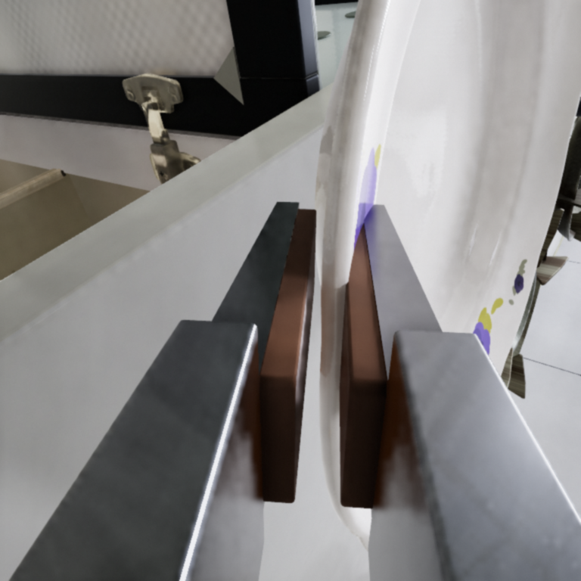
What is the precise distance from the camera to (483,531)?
0.84 inches

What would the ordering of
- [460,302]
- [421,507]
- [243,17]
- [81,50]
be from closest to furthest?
[421,507], [460,302], [243,17], [81,50]

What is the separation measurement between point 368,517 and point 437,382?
7.2 cm

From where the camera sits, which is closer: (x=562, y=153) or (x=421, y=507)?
(x=421, y=507)

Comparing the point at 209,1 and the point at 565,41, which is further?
the point at 209,1

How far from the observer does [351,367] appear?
0.135 ft

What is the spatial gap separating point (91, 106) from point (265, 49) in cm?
20.4

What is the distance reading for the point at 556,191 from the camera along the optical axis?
8.38 inches

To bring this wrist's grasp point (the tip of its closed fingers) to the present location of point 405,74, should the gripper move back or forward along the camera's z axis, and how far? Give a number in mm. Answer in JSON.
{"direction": "forward", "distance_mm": 34}

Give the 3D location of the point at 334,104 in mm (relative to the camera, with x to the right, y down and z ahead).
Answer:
(9, -38, 99)

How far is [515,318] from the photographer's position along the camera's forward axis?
0.211m

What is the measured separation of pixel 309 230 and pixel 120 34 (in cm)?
35.6

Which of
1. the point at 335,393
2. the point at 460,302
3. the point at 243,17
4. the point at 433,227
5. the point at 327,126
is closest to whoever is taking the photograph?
the point at 335,393

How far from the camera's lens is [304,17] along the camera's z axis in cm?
26.2

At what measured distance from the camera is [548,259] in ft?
2.055

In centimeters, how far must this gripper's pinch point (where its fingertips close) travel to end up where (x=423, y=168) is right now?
7.3

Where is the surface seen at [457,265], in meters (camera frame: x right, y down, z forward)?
(0.066, -0.010, 0.190)

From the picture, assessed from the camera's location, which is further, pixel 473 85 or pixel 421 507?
pixel 473 85

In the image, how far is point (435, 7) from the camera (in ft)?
0.401

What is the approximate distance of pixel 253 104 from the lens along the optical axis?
30.7cm

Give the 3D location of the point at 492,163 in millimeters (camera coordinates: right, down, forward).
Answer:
(79, -50, 190)

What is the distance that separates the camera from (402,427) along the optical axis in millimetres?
31

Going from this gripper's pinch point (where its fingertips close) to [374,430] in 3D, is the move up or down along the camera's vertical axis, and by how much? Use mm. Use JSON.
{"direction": "down", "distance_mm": 19}

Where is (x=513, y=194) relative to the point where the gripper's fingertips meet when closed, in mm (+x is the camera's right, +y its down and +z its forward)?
(83, -31, 111)

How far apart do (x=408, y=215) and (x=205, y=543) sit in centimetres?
12.8

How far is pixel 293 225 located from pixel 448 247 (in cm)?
12.8

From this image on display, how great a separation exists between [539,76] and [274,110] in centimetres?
16.4
